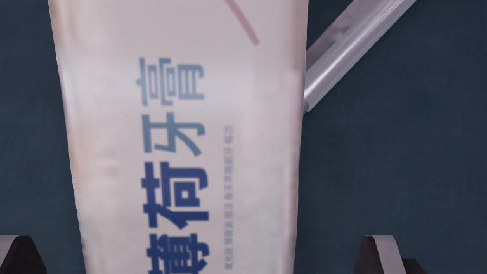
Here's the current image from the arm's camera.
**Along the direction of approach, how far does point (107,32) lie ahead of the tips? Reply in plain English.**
18 mm along the approach axis.

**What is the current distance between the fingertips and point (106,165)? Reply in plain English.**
32 mm, roughly.

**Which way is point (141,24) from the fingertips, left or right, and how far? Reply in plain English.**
12 mm left, roughly.

